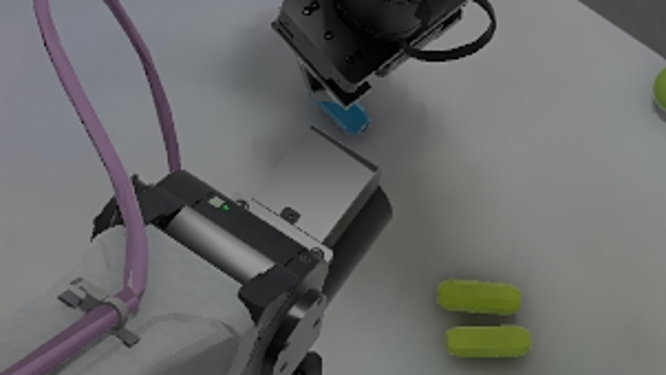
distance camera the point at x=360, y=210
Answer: ~21.7 inches
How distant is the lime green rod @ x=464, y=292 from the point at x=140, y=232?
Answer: ~15.9 inches
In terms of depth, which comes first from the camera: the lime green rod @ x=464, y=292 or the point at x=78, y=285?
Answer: The point at x=78, y=285
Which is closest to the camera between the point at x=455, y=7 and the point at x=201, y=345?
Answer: The point at x=201, y=345
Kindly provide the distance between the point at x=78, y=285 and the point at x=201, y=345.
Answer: ~1.7 inches
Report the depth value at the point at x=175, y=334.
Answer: ~15.4 inches
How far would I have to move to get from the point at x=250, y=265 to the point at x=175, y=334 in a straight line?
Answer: ~2.4 inches
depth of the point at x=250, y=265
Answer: ~17.5 inches
